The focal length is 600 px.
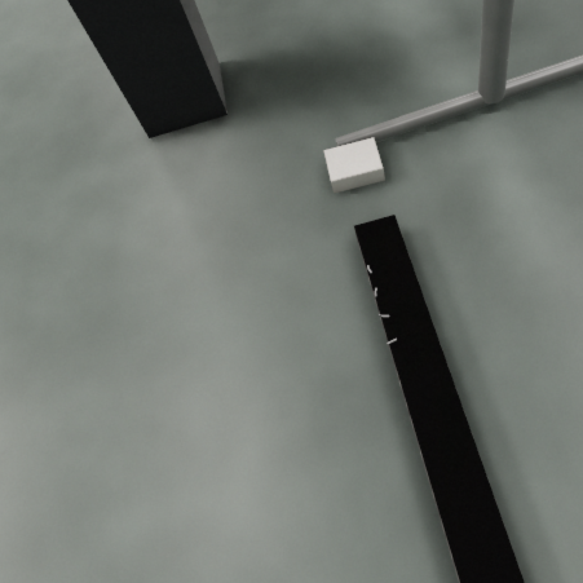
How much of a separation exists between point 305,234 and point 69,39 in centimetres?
74.9

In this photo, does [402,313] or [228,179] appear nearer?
[402,313]

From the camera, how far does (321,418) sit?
0.705 metres

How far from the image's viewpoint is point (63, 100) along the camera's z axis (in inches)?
43.71

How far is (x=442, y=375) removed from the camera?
0.661m

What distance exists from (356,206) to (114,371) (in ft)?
1.307

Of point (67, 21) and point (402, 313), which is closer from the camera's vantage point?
point (402, 313)

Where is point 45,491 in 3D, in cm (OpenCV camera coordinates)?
(-29.7, 24.1, 73.5)

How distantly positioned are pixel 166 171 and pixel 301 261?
0.301m

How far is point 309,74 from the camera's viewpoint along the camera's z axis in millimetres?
997

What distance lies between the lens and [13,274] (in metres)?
0.920

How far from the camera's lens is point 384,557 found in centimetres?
62.1

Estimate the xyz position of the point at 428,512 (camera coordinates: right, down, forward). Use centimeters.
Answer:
(14.1, 22.7, 63.2)

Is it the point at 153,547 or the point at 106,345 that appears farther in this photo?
the point at 106,345

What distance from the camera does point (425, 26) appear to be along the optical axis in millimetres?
993

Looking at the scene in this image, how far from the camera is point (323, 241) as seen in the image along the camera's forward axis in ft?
2.707

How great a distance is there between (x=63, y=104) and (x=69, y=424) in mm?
634
